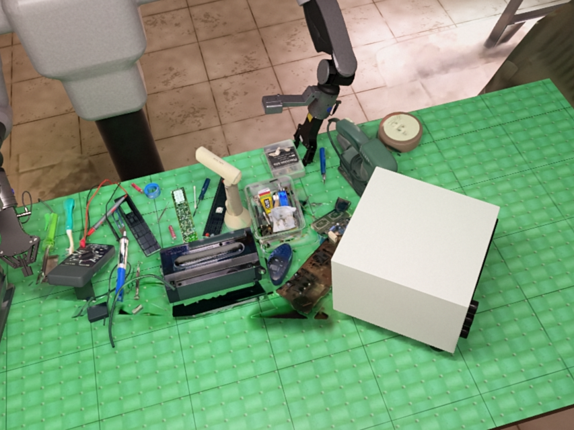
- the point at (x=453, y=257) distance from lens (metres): 1.2
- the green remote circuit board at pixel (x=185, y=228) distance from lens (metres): 1.6
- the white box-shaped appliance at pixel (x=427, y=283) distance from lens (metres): 1.1
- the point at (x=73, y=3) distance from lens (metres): 1.3
